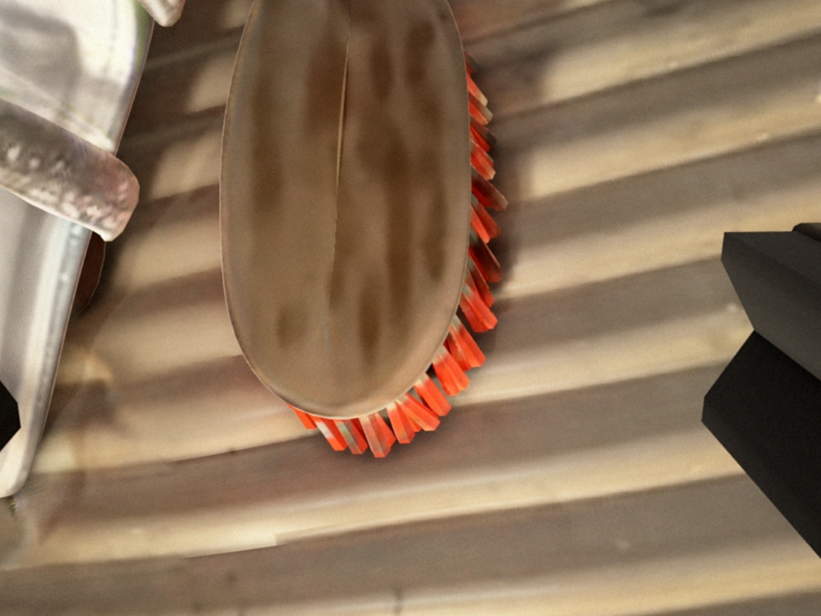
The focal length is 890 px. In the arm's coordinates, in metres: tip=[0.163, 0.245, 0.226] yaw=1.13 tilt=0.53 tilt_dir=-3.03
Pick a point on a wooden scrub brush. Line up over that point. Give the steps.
Wooden scrub brush: pixel (309, 182)
Spot straight below the gripper: (511, 373)
Error right in the picture ≈ -0.041 m
Error up in the picture ≈ 0.045 m
Picture right, in the arm's axes = (cos(yaw), sin(yaw)) = (cos(1.13), sin(1.13)) = (0.427, 0.904)
Picture up, in the arm's axes = (-sin(yaw), cos(yaw)) = (-0.904, 0.427)
Move = error right × picture right + error up × picture up = -0.041 × (0.427, 0.904) + 0.045 × (-0.904, 0.427) = (-0.058, -0.018) m
Goal = tip + move = (0.163, 0.245) + (-0.058, -0.018) = (0.105, 0.227) m
Length of the move = √((-0.058)² + (-0.018)²) = 0.061 m
Lined up before moving (within 0.02 m)? 0.061 ≥ 0.02, so no
